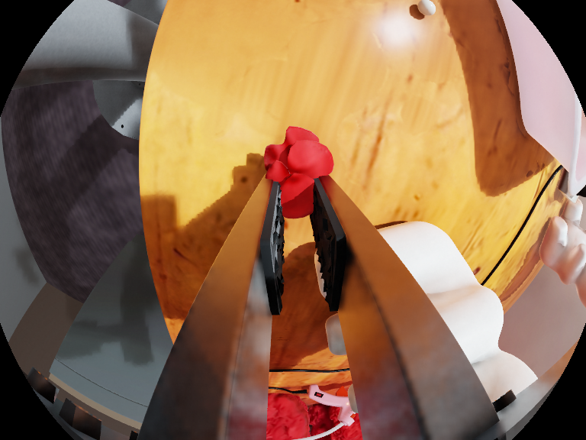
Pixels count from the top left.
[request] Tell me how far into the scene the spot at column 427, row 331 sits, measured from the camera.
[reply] about 1.8 cm
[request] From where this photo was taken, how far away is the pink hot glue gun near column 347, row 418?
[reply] about 23.6 cm
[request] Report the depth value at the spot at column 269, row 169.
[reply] about 7.5 cm
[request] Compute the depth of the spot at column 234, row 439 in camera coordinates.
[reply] about 1.2 cm
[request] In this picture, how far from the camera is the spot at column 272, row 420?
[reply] about 27.2 cm
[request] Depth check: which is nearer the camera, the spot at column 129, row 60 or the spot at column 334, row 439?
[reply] the spot at column 129, row 60
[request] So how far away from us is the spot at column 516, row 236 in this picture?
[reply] about 16.0 cm
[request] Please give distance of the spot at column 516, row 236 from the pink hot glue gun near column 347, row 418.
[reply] about 36.7 cm
